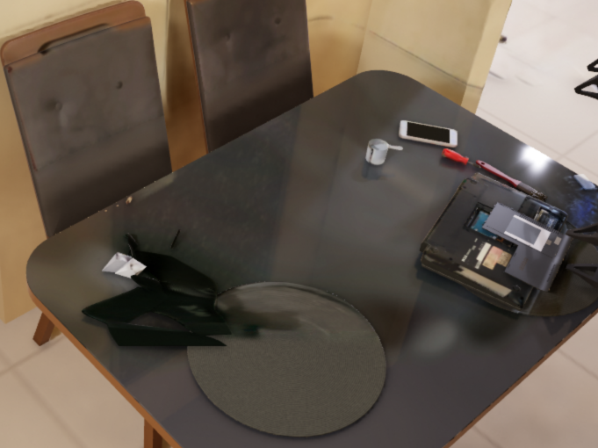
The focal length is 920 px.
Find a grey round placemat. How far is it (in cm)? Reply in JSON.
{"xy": [318, 366], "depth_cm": 176.8}
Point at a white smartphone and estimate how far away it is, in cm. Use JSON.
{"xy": [417, 133], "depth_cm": 236.1}
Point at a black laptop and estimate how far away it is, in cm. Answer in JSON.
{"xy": [479, 250], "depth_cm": 199.7}
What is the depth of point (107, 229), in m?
2.02
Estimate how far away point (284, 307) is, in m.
1.88
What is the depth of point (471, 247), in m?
2.00
